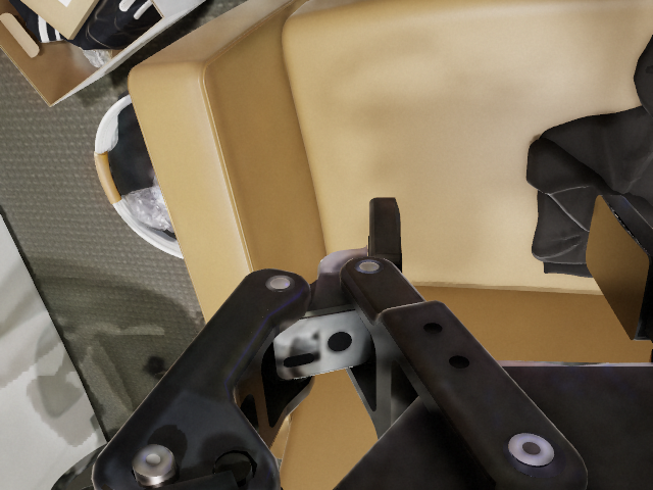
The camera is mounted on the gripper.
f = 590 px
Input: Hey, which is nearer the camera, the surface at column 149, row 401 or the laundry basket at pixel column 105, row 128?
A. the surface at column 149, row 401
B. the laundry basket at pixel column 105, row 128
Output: A
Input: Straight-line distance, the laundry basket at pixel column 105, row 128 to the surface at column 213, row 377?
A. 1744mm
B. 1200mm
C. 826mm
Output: B
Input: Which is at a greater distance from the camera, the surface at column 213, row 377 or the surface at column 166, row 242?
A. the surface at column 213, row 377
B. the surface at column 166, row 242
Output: B
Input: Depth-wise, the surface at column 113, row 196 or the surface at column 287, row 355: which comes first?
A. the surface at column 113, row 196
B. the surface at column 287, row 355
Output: B
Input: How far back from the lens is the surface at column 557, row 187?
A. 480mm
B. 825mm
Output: B
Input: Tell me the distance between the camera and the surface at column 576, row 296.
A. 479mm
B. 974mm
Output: B
